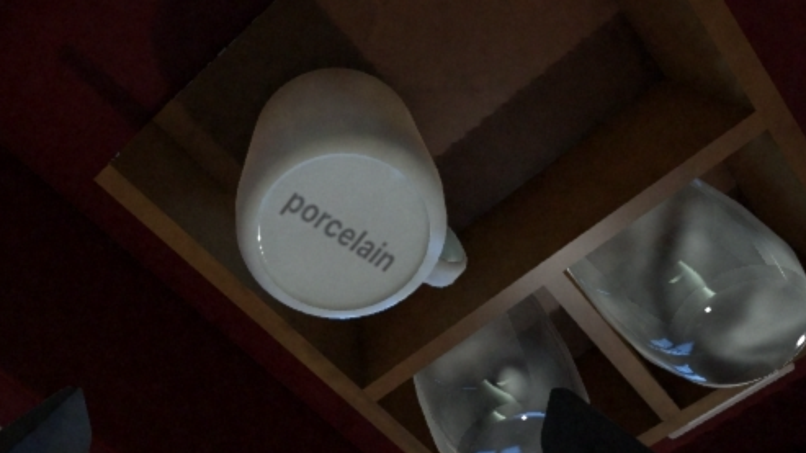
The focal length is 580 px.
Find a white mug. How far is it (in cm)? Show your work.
Position in the image: (355, 192)
Endpoints: (237, 227), (433, 161)
Size in pixels = √((433 − 237)² + (227 − 161)²) = 207 px
Physical size ≈ 6.8 cm
Depth = focal length × physical size / size in pixels = 580 × 6.8 / 207 = 19.1 cm
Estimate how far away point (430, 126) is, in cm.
27.3
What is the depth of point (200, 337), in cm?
30.2
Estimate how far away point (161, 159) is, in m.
0.248
